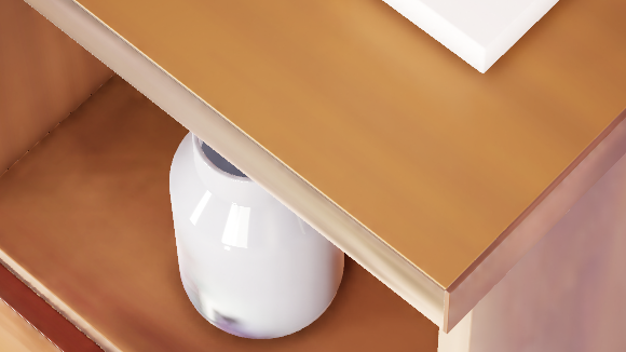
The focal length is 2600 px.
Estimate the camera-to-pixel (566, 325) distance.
The depth is 1.12 m.

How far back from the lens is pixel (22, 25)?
1.35 m or so.

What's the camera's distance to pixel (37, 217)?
1.41 m, roughly.

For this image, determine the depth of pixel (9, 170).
Depth: 1.43 m.

